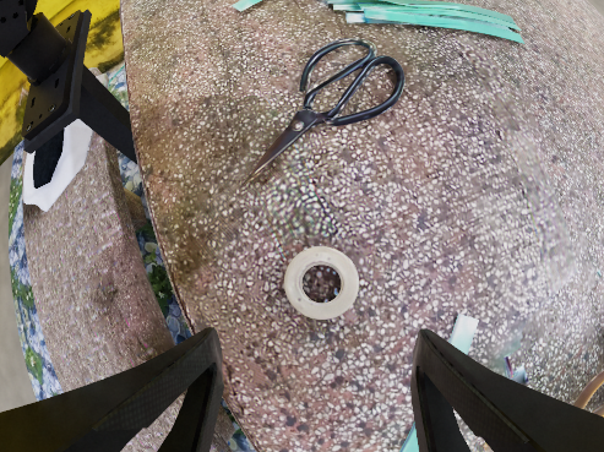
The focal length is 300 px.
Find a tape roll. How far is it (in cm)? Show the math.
Position in the image: (338, 303)
Endpoints: (284, 282), (358, 282)
Span in the image = 358 - 284 = 74 px
Real span ≈ 4.2 cm
Depth = focal length * real span / span in the image = 300 * 4.2 / 74 = 17.0 cm
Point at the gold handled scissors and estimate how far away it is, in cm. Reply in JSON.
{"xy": [589, 391], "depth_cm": 12.8}
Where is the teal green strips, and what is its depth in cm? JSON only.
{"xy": [397, 17], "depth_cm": 23.6}
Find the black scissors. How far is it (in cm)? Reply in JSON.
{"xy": [300, 121], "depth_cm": 20.8}
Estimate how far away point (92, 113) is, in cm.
31.0
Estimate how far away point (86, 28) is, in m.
0.26
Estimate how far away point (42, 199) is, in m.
0.45
